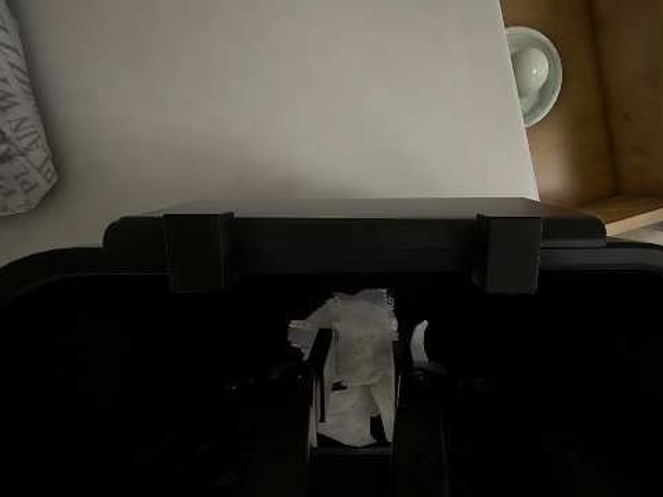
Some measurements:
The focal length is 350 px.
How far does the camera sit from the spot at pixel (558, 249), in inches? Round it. roughly 3 inches
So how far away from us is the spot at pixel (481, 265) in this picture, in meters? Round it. roughly 0.07 meters
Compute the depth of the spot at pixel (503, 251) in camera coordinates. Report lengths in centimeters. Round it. roughly 6 centimeters
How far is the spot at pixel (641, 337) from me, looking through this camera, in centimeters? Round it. roughly 10 centimeters
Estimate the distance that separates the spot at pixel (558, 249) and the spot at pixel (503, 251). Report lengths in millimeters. roughly 16 millimeters
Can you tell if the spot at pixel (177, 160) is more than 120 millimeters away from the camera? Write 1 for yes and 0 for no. 1
